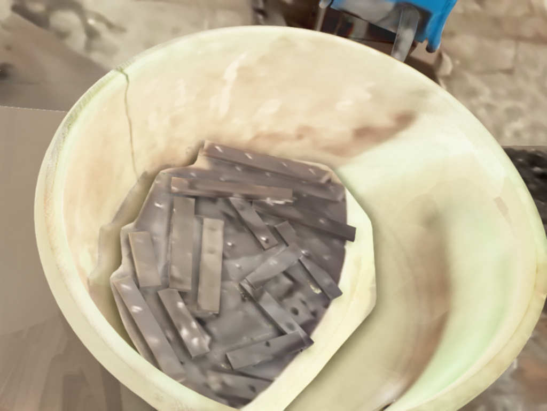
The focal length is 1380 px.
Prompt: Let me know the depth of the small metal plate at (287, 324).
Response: 116 centimeters

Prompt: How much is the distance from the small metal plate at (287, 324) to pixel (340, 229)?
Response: 12 centimeters

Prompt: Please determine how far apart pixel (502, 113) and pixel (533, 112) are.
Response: 6 centimeters

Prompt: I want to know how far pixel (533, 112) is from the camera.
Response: 242 centimeters

